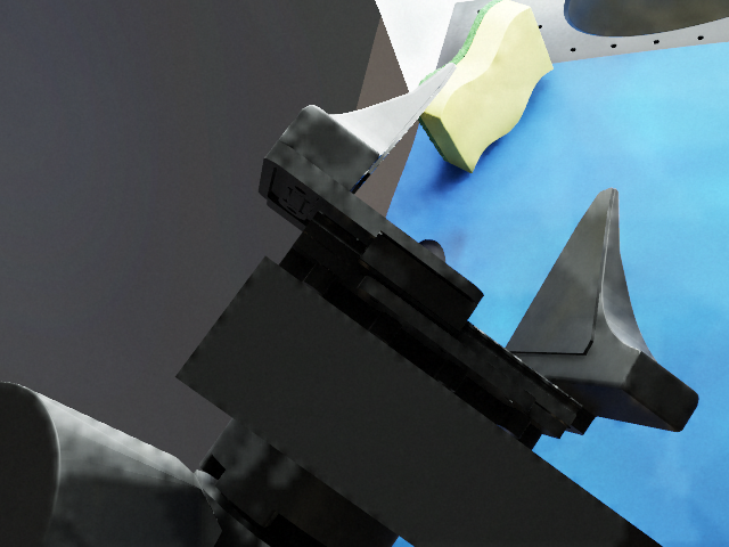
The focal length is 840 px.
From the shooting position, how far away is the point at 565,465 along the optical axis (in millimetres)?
455

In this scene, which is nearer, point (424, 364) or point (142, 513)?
point (142, 513)

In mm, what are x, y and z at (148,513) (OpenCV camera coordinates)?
(-45, 49, 175)

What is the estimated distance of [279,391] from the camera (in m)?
0.142

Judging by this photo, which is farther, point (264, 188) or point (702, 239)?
point (702, 239)

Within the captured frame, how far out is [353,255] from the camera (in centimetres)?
20.0

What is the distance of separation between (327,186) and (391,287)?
2.9 cm

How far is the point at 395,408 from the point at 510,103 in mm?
484

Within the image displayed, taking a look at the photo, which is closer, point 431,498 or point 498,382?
point 431,498

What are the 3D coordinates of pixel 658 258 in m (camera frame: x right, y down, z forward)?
(0.177, -0.009, 0.507)

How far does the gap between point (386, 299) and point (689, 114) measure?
1.434 ft

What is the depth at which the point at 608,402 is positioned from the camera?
22.5 cm

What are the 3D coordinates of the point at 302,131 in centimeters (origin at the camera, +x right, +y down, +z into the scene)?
(-1.4, -3.3, 19.5)

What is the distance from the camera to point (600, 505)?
14.9 cm

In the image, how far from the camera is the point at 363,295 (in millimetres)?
201

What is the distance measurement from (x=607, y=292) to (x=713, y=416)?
231 mm

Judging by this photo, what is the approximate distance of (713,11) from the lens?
402mm

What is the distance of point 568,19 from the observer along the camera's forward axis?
0.339 m

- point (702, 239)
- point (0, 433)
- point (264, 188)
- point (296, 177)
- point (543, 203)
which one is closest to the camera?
point (0, 433)

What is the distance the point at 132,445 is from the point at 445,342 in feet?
0.243

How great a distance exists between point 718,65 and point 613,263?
0.377 m

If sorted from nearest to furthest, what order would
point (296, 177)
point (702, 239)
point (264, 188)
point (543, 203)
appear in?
point (296, 177)
point (264, 188)
point (702, 239)
point (543, 203)

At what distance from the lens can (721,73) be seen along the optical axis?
570mm
